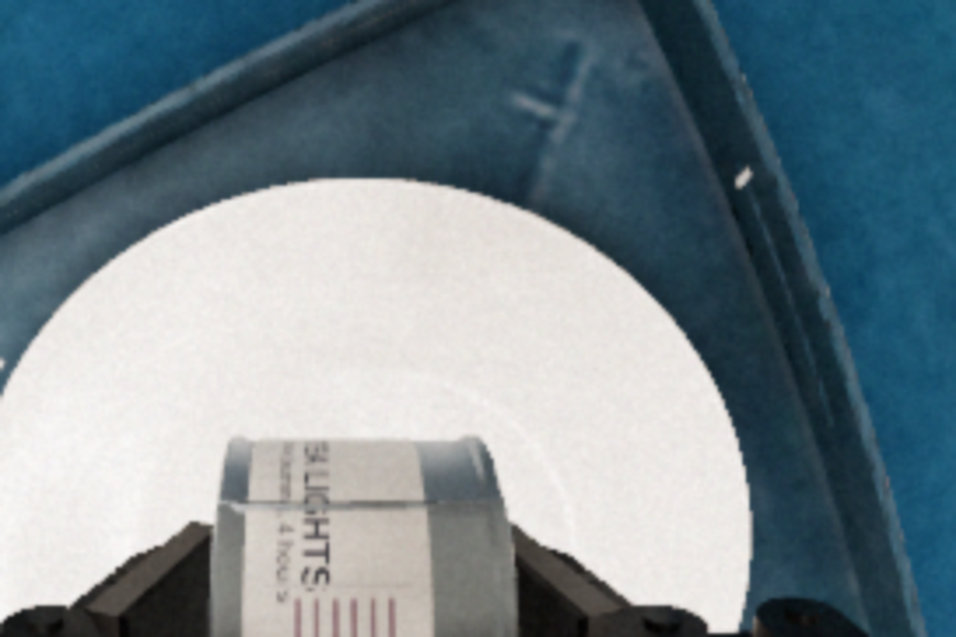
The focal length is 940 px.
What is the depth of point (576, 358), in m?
0.228
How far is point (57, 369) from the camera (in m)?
0.225
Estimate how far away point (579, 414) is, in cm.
23.3
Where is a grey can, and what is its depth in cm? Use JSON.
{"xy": [411, 470], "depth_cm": 12.3}
